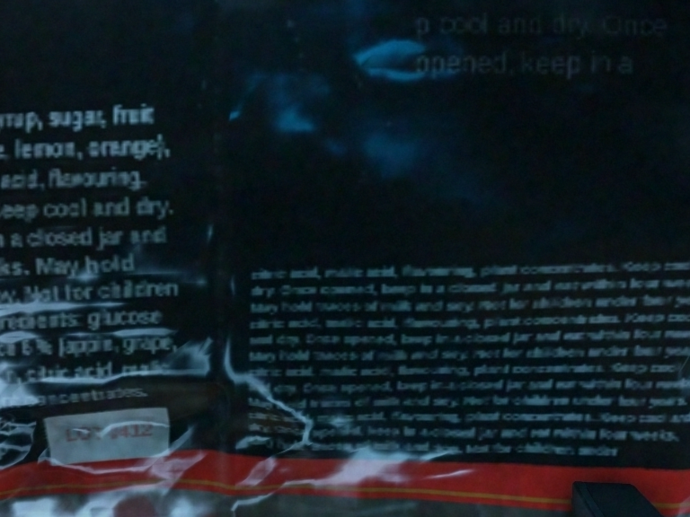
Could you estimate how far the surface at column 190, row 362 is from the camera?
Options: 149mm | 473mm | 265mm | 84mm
84mm

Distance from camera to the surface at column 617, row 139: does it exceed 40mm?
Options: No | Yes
Yes

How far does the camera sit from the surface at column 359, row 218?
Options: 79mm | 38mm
79mm

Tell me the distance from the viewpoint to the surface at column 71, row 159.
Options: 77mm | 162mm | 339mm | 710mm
77mm

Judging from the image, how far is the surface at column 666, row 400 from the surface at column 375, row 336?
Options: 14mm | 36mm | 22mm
36mm

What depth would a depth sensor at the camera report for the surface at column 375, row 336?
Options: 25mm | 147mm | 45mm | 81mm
81mm

